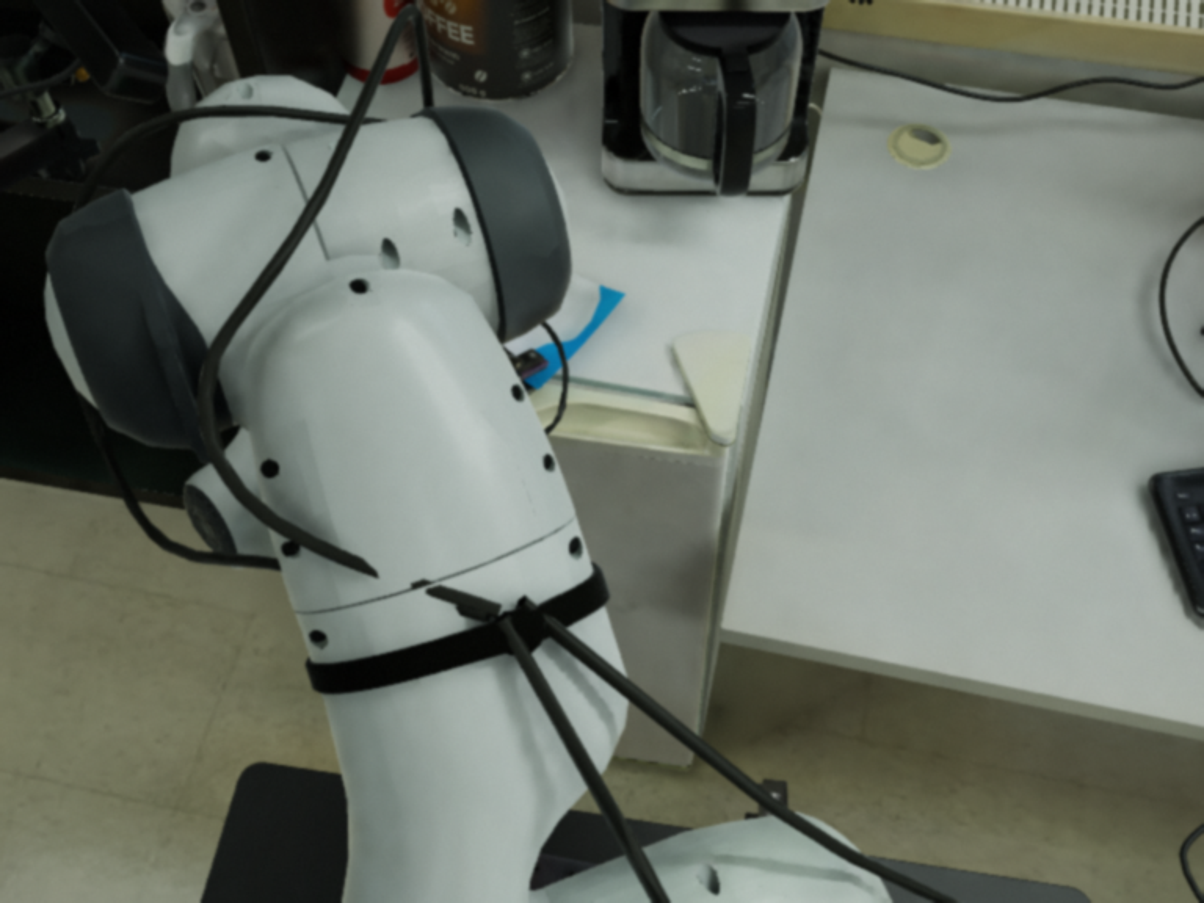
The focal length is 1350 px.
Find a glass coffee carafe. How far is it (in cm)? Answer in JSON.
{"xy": [714, 83], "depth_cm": 117.3}
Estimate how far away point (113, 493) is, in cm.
212.5
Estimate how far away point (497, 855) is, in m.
0.460
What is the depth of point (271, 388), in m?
0.465
